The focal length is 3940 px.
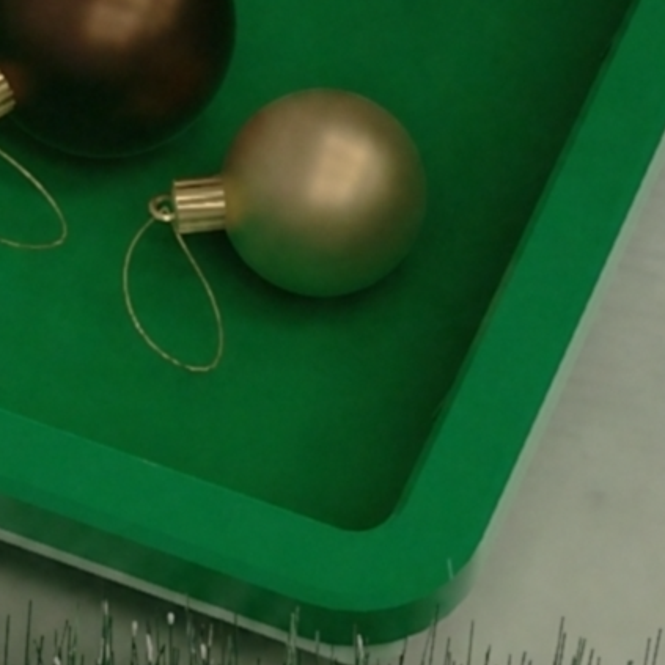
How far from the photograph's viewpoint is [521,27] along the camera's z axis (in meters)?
0.626

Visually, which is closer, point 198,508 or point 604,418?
point 198,508

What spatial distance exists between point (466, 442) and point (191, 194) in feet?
0.270

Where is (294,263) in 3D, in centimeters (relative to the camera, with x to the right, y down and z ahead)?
(-0.6, -1.0, 57.6)

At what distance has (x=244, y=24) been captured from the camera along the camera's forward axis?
625 mm

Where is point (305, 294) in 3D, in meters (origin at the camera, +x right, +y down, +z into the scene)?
(-0.004, -0.006, 0.586)

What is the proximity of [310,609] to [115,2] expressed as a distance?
0.115 metres

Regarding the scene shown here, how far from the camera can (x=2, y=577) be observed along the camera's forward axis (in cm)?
57.7

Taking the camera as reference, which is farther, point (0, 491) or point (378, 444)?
point (378, 444)

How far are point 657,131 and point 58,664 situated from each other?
128mm

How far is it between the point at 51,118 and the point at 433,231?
62 millimetres

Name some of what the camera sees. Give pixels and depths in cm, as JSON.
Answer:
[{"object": "brown ball ornament", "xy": [88, 7], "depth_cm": 57.8}, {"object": "gold ball ornament", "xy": [360, 206], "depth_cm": 57.3}]

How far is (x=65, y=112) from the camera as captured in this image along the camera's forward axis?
58.5 cm

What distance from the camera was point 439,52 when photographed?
2.044 ft

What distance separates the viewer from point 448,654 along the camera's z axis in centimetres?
52.1

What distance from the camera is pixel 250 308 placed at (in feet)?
1.946

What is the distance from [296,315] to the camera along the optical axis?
59.3cm
